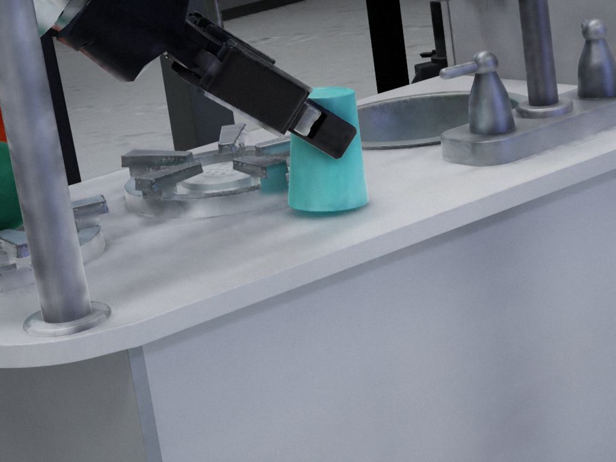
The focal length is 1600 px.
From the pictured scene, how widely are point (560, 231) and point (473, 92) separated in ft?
0.348

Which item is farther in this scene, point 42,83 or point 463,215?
point 463,215

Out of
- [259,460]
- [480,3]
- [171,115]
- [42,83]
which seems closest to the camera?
[42,83]

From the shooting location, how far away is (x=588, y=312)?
3.342ft

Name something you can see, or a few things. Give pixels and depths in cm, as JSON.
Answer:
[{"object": "tap spout", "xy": [545, 95], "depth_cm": 104.5}, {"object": "faucet handle", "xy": [591, 85], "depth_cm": 107.2}]

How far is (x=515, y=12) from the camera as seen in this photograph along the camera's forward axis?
4.033ft

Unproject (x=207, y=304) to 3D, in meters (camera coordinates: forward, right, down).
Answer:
(0.825, -0.052, 0.038)

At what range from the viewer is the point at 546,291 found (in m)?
0.992

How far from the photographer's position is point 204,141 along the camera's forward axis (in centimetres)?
203.2

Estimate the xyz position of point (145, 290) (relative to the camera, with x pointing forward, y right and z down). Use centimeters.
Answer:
(85.0, -8.6, 3.2)

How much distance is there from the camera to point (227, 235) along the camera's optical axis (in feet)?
3.057

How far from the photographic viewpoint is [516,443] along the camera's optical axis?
99.4 cm

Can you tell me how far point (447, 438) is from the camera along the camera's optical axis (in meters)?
0.957

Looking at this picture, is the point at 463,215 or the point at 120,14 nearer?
the point at 120,14

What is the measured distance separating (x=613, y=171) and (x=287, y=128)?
24.1 cm

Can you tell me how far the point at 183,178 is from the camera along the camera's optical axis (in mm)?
999

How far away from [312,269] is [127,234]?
0.496 ft

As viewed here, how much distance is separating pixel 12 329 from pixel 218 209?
0.647 feet
